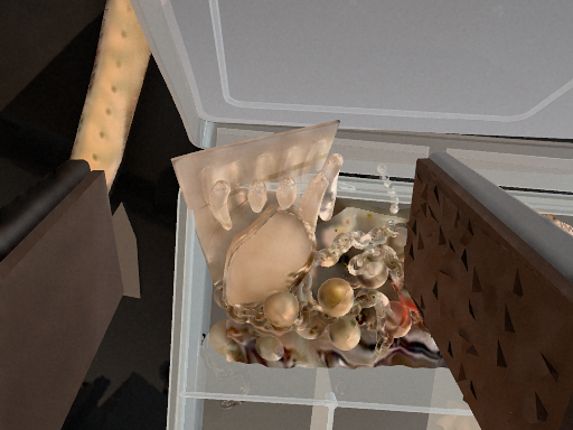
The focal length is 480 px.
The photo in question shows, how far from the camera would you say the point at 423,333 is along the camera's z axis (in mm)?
152

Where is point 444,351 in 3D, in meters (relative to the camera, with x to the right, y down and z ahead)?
(0.023, 0.020, 0.071)

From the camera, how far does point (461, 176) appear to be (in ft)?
0.24

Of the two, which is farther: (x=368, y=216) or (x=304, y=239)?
(x=368, y=216)

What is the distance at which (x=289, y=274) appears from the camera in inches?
5.16

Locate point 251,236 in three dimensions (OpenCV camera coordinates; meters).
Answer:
(-0.009, 0.006, 0.122)

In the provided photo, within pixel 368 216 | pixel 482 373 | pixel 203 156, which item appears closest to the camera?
pixel 482 373

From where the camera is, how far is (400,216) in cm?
15.1

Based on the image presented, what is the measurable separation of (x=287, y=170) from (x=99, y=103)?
7.4 cm

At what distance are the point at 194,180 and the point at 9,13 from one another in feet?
0.31

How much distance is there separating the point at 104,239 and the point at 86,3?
0.11 metres

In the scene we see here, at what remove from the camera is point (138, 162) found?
0.530ft

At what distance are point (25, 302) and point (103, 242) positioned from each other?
0.089ft

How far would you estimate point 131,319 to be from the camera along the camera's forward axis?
0.17 metres

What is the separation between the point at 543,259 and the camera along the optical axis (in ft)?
0.17

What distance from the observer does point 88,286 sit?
0.237ft

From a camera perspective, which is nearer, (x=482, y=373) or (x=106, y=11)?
(x=482, y=373)
